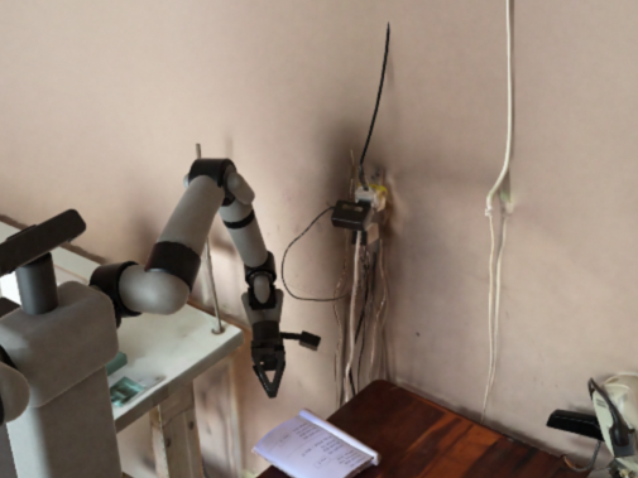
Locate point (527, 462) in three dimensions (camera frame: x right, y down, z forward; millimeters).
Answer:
(406, 435, 2142)

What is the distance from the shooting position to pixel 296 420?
2.233m

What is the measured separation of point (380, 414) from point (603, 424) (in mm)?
494

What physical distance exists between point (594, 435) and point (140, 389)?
3.247 feet

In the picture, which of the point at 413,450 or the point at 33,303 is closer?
the point at 33,303

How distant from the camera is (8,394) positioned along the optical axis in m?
1.587

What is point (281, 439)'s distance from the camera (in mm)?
2177

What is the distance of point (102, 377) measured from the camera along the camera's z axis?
1885 mm

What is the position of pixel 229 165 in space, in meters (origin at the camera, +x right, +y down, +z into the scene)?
(-0.162, -0.132, 1.999)

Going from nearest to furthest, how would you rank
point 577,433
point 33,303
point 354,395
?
point 33,303
point 577,433
point 354,395

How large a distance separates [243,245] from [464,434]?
1.926 feet

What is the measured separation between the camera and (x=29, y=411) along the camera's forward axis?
178.4 centimetres

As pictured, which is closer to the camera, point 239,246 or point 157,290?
point 157,290

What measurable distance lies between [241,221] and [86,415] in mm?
470

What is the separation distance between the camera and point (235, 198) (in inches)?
80.99

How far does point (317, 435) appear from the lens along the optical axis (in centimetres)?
218.5

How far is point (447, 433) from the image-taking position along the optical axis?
7.299 ft

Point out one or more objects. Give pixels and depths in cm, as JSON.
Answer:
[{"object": "black power adapter", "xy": [361, 217], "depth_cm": 212.0}, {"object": "white open notebook", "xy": [306, 433], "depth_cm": 219.1}]
